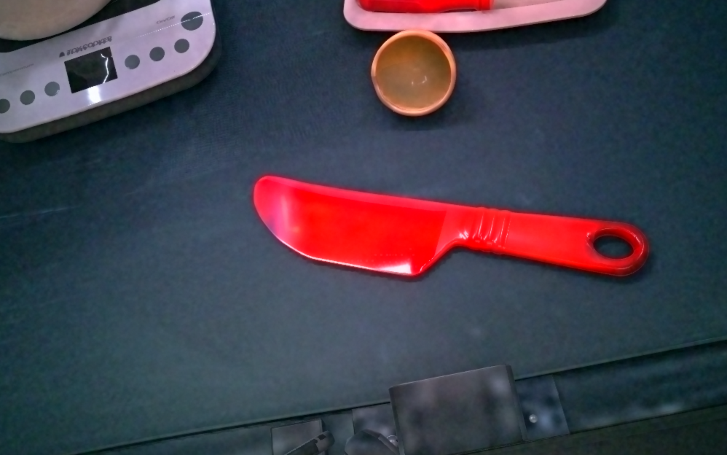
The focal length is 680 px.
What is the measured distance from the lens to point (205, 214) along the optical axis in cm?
35.8

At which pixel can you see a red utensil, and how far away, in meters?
[391, 227], 0.329 meters

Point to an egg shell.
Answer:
(429, 66)

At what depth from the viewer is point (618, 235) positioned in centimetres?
30.7

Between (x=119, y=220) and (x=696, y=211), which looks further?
(x=119, y=220)

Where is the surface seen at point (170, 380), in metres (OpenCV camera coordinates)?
(-0.088, 0.070, 0.312)

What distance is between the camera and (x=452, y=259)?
319 mm

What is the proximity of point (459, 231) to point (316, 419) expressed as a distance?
0.351 feet

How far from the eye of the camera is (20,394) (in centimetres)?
32.2

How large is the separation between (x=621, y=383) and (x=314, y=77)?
232 millimetres

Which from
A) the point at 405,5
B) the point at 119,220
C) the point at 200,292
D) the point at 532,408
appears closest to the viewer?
the point at 532,408

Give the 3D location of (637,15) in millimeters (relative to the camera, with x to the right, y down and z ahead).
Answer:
(151, -117, 377)

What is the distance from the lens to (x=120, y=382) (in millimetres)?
316

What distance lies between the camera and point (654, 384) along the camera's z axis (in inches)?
10.85

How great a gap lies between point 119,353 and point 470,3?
0.26 metres

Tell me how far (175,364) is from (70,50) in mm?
198

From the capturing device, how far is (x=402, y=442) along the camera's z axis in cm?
23.6

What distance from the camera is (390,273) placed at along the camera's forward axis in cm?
32.1

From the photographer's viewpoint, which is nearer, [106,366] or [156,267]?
[106,366]
